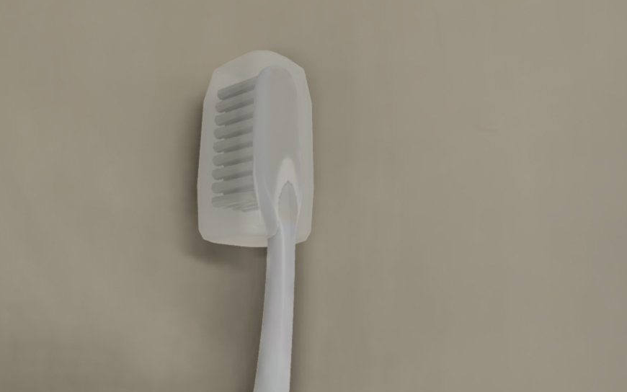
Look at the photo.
(1) How far into the scene is the point at [453, 103], counting from the camera?
Options: 255 millimetres | 27 millimetres | 120 millimetres | 56 millimetres
Solution: 120 millimetres
(2) depth from camera for the point at [59, 329]
Options: 104 millimetres | 38 millimetres | 63 millimetres | 172 millimetres
Solution: 104 millimetres
(3) i need the depth for the point at [452, 33]
Options: 252 millimetres | 123 millimetres | 1052 millimetres | 515 millimetres
Solution: 123 millimetres
(4) If I'm looking through this camera, how far away is the point at [339, 32]?
Options: 242 millimetres | 122 millimetres
Solution: 122 millimetres
(5) What distance separates the point at [234, 301] from the camera?
Options: 51 millimetres | 108 millimetres
Solution: 108 millimetres
(6) Along the viewing direction, how far away is the point at [38, 334]?
Options: 216 millimetres | 104 millimetres | 50 millimetres
Solution: 104 millimetres
(7) Between the point at [38, 334] and the point at [135, 227], what's the distance?
Options: 126 millimetres | 75 millimetres | 27 millimetres | 45 millimetres
Solution: 27 millimetres
